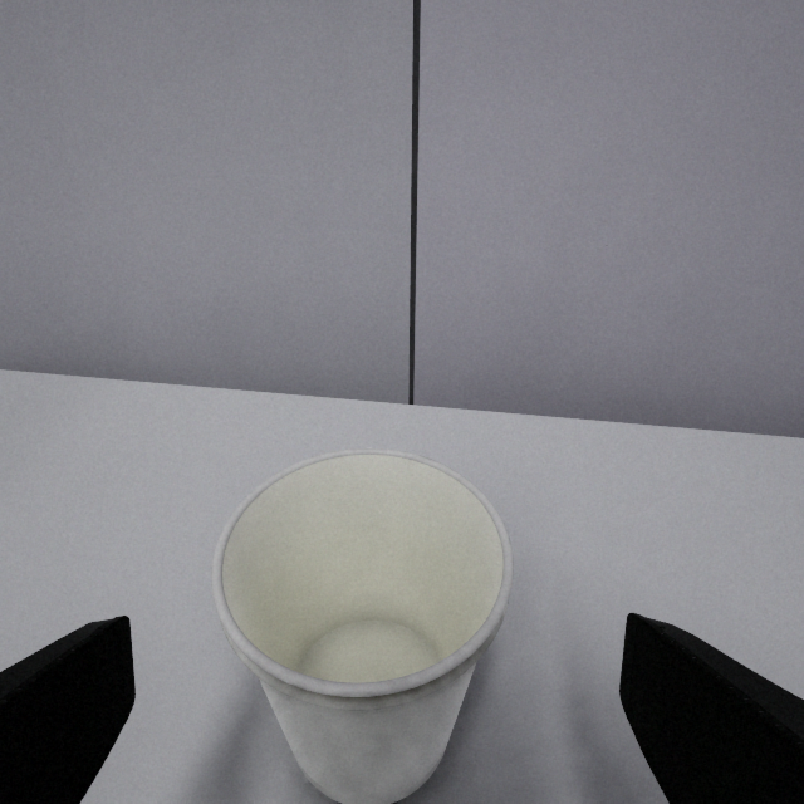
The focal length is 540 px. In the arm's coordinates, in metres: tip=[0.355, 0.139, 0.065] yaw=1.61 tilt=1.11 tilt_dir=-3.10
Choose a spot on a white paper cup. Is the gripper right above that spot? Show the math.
White paper cup: pixel (368, 613)
Where the gripper would land: (382, 763)
Gap right in the picture ≈ -0.007 m
Gap up in the picture ≈ 0.056 m
Picture right, in the arm's axes = (cos(yaw), sin(yaw)) = (cos(1.61), sin(1.61)) = (-0.039, 0.999)
Picture up, in the arm's axes = (-sin(yaw), cos(yaw)) = (-0.999, -0.039)
Move = gap right * picture right + gap up * picture up = -0.007 * (-0.039, 0.999) + 0.056 * (-0.999, -0.039) = (-0.056, -0.009) m
Target = tip + move = (0.355, 0.139) + (-0.056, -0.009) = (0.299, 0.130) m
Distance to move = sqrt((-0.056)^2 + (-0.009)^2) = 0.057 m
Lined up (within 0.02 m)? 0.057 >= 0.02, so no
